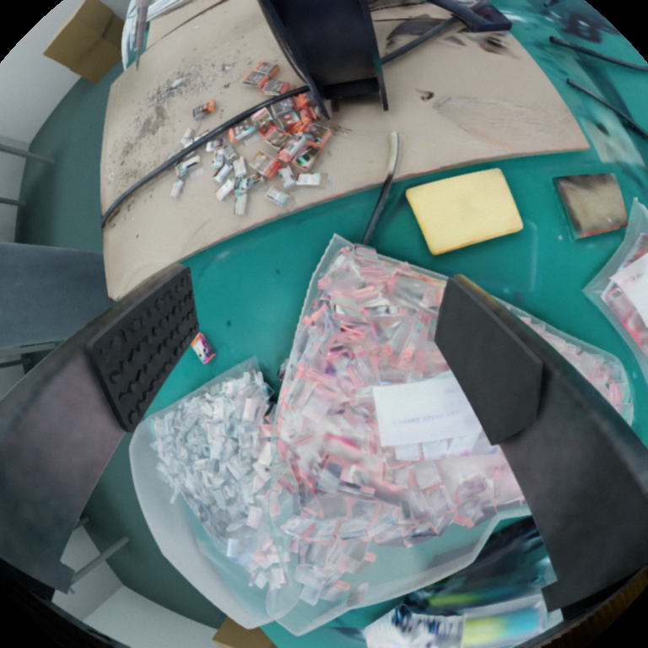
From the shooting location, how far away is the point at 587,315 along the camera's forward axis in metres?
0.128

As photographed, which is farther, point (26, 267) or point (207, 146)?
point (26, 267)

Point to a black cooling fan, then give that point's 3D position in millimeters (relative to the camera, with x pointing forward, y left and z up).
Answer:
(349, 59), at (94, -12, 124)

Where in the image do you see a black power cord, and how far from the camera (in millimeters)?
(213, 133), 163 millimeters

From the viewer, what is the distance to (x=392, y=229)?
15.6 centimetres

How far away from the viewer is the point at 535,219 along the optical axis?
13.3 cm

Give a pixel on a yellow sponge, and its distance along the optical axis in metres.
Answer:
(442, 202), 0.142 metres

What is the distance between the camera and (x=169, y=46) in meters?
0.174

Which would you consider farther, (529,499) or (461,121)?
(461,121)

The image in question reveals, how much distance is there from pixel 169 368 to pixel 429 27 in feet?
0.905

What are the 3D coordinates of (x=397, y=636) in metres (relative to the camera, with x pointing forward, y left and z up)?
(0.128, -0.061, -0.257)

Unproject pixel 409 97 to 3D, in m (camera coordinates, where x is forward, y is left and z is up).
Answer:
(0.138, -0.055, 0.145)

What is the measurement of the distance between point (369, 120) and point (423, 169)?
48mm

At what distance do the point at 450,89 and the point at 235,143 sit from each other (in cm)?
15.1

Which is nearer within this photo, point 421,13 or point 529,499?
point 529,499

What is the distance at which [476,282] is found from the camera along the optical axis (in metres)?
0.146

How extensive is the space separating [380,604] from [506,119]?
1.332 ft

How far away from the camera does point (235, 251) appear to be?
180mm

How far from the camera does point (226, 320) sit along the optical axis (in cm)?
18.6

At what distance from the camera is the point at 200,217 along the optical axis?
0.575ft
